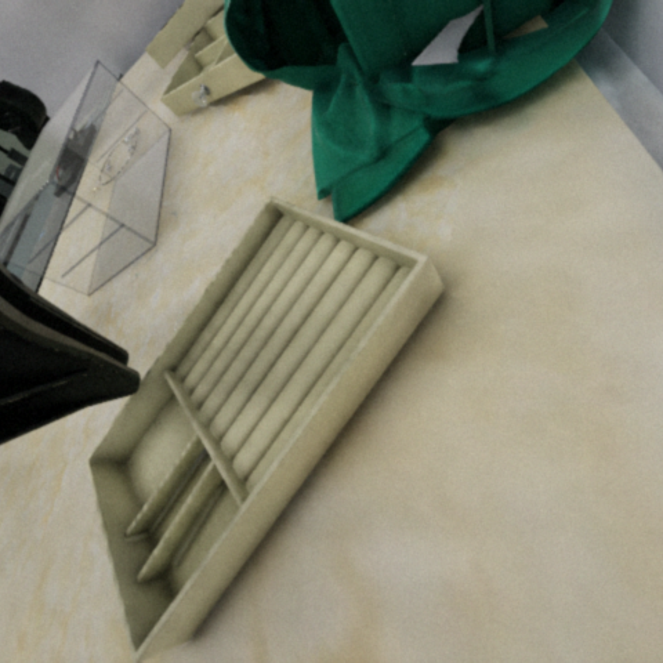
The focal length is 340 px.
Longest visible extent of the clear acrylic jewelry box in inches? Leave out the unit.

10.4

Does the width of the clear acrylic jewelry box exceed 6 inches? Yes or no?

yes

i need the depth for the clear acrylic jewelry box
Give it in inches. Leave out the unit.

13.2

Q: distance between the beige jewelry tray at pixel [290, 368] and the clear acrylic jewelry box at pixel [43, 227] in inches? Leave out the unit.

12.7

